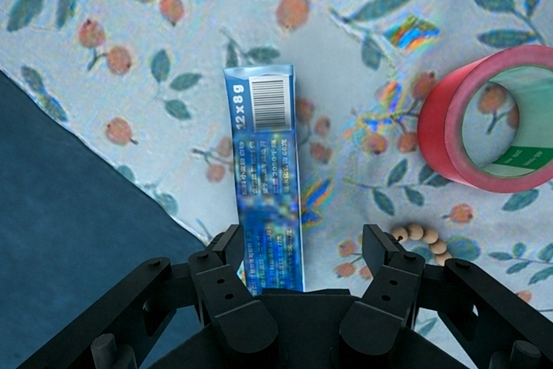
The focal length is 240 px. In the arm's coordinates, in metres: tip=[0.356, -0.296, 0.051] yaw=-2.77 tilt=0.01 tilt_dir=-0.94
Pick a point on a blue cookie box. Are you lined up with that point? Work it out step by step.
Blue cookie box: at (257, 112)
Spot straight below the gripper: (301, 201)
Gap right in the picture ≈ -0.032 m
Gap up in the picture ≈ 0.079 m
Picture right, in the arm's axes = (cos(yaw), sin(yaw)) = (cos(-2.77), sin(-2.77)) = (-0.932, -0.363)
Picture up, in the arm's axes = (-sin(yaw), cos(yaw)) = (0.363, -0.932)
Move = gap right × picture right + gap up × picture up = -0.032 × (-0.932, -0.363) + 0.079 × (0.363, -0.932) = (0.059, -0.062) m
Goal = tip + move = (0.356, -0.296) + (0.059, -0.062) = (0.415, -0.358) m
Length of the move = √(0.059² + (-0.062)²) = 0.086 m
Lined up (within 0.02 m)? 0.086 ≥ 0.02, so no
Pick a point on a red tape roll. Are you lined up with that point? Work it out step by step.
Red tape roll: at (536, 68)
Spot straight below the gripper: (301, 201)
Gap right in the picture ≈ 0.160 m
Gap up in the picture ≈ 0.105 m
Picture right, in the arm's axes = (cos(yaw), sin(yaw)) = (cos(-2.77), sin(-2.77)) = (-0.932, -0.363)
Picture up, in the arm's axes = (-sin(yaw), cos(yaw)) = (0.363, -0.932)
Move = gap right × picture right + gap up × picture up = 0.160 × (-0.932, -0.363) + 0.105 × (0.363, -0.932) = (-0.111, -0.156) m
Goal = tip + move = (0.356, -0.296) + (-0.111, -0.156) = (0.245, -0.452) m
Length of the move = √((-0.111)² + (-0.156)²) = 0.191 m
Lined up (within 0.02 m)? 0.191 ≥ 0.02, so no
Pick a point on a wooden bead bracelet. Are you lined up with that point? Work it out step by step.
Wooden bead bracelet: at (397, 232)
Spot straight below the gripper: (301, 201)
Gap right in the picture ≈ 0.089 m
Gap up in the picture ≈ -0.027 m
Picture right, in the arm's axes = (cos(yaw), sin(yaw)) = (cos(-2.77), sin(-2.77)) = (-0.932, -0.363)
Picture up, in the arm's axes = (-sin(yaw), cos(yaw)) = (0.363, -0.932)
Move = gap right × picture right + gap up × picture up = 0.089 × (-0.932, -0.363) + (-0.027) × (0.363, -0.932) = (-0.093, -0.007) m
Goal = tip + move = (0.356, -0.296) + (-0.093, -0.007) = (0.263, -0.303) m
Length of the move = √((-0.093)² + (-0.007)²) = 0.093 m
Lined up (within 0.02 m)? 0.093 ≥ 0.02, so no
